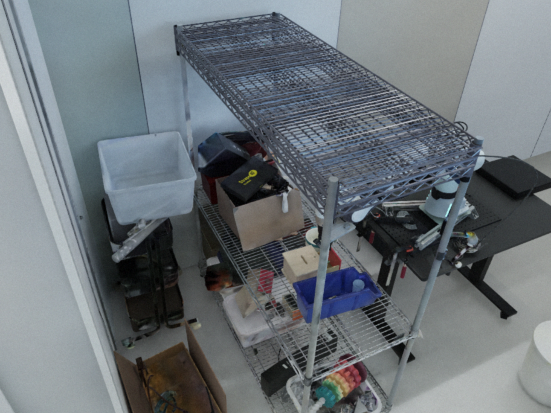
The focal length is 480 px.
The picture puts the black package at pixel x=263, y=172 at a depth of 237 centimetres.
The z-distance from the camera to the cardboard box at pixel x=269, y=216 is 232 centimetres.
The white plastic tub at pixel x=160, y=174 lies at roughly 258 centimetres from the camera.
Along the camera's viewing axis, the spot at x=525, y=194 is 265 centimetres out.
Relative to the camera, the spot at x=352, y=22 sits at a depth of 267 centimetres.
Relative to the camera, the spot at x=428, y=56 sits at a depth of 308 centimetres.
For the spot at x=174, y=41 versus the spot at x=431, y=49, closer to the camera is the spot at x=174, y=41.
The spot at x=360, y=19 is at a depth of 268 centimetres.
